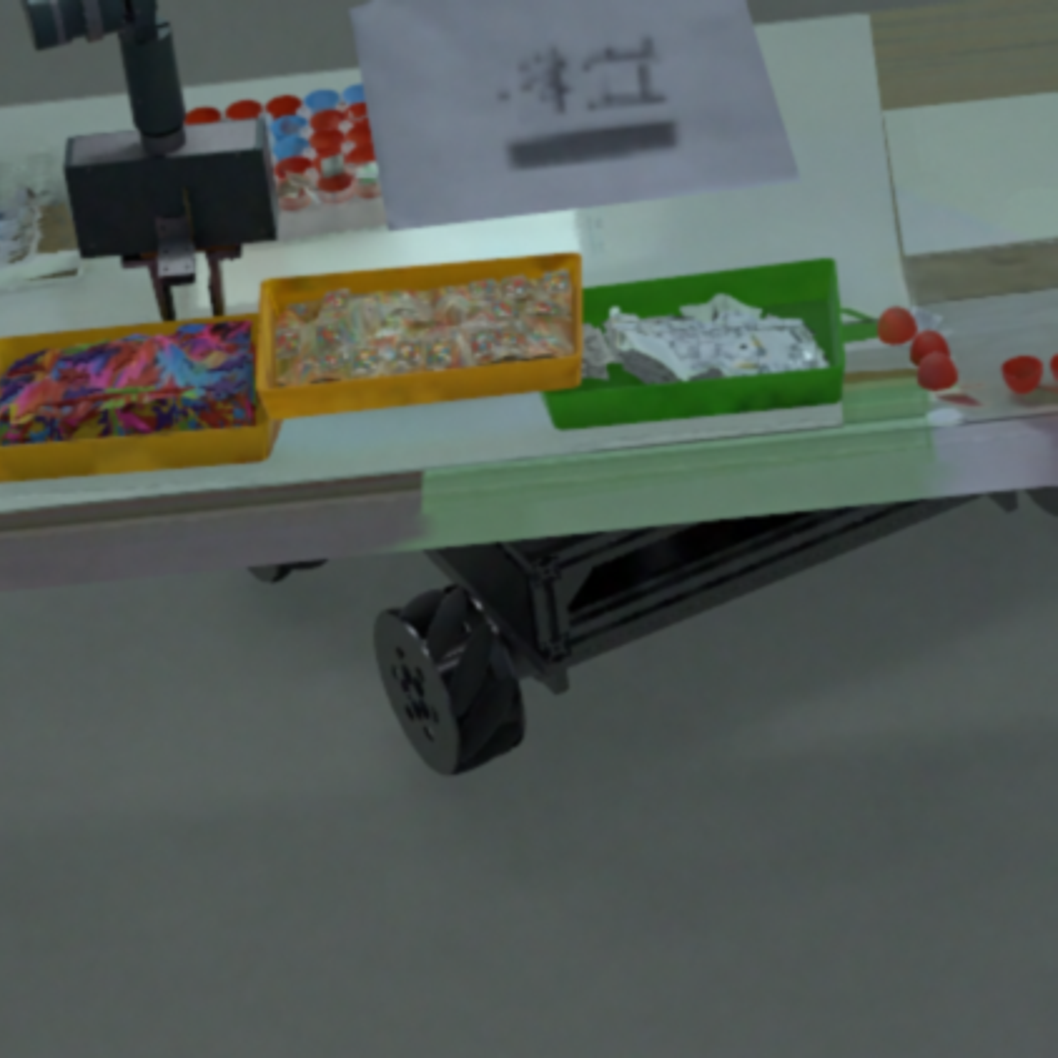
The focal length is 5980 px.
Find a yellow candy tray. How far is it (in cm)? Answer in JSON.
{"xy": [272, 292], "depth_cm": 450.0}
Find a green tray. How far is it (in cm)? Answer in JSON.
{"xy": [753, 392], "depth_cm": 438.4}
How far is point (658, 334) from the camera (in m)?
4.45
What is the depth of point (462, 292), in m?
4.46
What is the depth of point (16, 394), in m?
4.49
